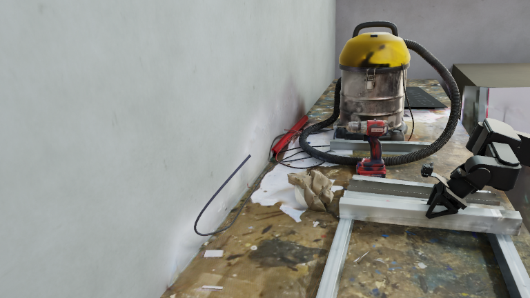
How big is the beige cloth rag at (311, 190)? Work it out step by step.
Real size ≈ 13.6 cm
Edge pixels: (295, 195), (332, 185)
Size in the image = √((332 - 295)² + (195 - 185)²) = 38 px
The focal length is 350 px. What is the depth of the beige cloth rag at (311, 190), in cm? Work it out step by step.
Depth = focal length · real size / size in the image = 350 · 13.6 / 38 = 125.3 cm
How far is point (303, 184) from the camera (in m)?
1.228
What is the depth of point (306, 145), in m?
1.679
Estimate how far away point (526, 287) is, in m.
0.772
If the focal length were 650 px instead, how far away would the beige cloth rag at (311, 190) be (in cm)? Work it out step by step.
Depth = focal length · real size / size in the image = 650 · 13.6 / 38 = 232.6 cm
